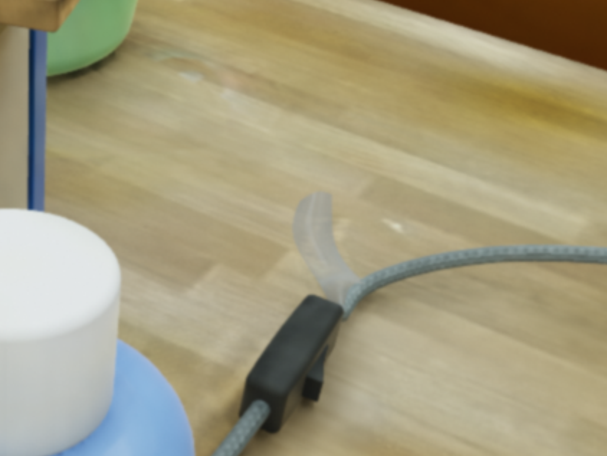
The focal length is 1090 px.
Question: Depth estimate for the spot at pixel x=235, y=179, please. (in centimeters)
Answer: 48 centimetres

Question: So is the grey power cord located at x=284, y=367 further from the camera than 20 centimetres, would you say? True or false?
Answer: True

Question: how far away is the spot at pixel x=226, y=338 from the camera in this shot
(in centimeters)
Answer: 38 centimetres

Question: For the spot at pixel x=553, y=226 and the spot at pixel x=291, y=380, how much farther from the camera is the first? (in centimeters)
Answer: 14 centimetres

Question: Which is more close to camera, the spot at pixel x=92, y=9 or the spot at pixel x=309, y=377?
Answer: The spot at pixel x=309, y=377

Question: The spot at pixel x=3, y=89 — depth? (in centimeters)
Answer: 32 centimetres

